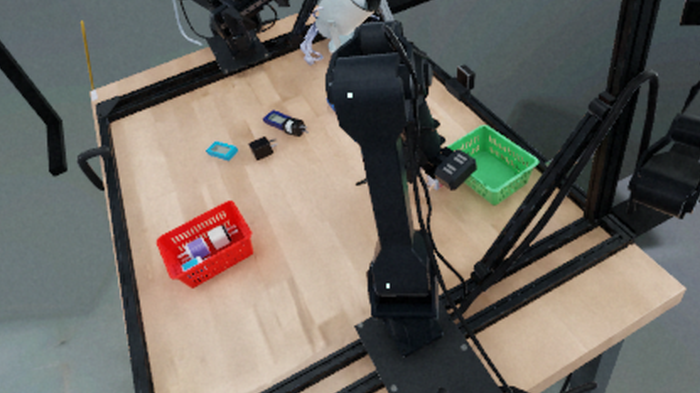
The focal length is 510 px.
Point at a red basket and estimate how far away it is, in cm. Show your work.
Pixel: (169, 253)
Opposite edges: (166, 268), (245, 224)
Size in pixels = √((245 − 166)² + (268 − 224)²) = 90 px
Real size ≈ 14.2 cm
Depth = focal length × real size / size in pixels = 510 × 14.2 / 90 = 80.5 cm
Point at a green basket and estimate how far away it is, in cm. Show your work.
Pixel: (493, 179)
Opposite edges: (455, 141), (522, 186)
Size in pixels = √((522 − 455)² + (186 − 141)²) = 81 px
Real size ≈ 14.8 cm
Depth = focal length × real size / size in pixels = 510 × 14.8 / 81 = 93.2 cm
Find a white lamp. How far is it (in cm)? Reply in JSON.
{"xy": [338, 27], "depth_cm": 125.3}
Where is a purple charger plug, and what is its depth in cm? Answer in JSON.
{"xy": [204, 250], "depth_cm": 89.6}
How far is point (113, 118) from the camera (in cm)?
125.1
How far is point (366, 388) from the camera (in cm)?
68.5
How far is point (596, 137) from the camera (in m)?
0.655
